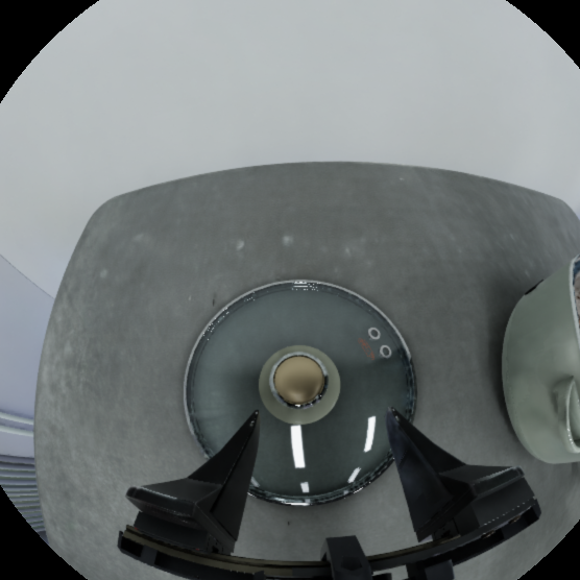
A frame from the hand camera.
* **the point at (222, 42) lateral offset relative to the gripper:** 0.124 m to the left
* **side offset from the gripper to the point at (533, 355):** 0.216 m to the right
* **TCP centering move for the point at (301, 43):** 0.013 m to the left and 0.368 m up
* **the point at (222, 42) distance along gripper axis:** 0.212 m
* **in-hand camera vertical offset from the tool axis to the point at (222, 42):** 0.373 m up
* **gripper approach distance the point at (301, 43):** 0.229 m
* **gripper advance to level with the point at (533, 355):** 0.035 m
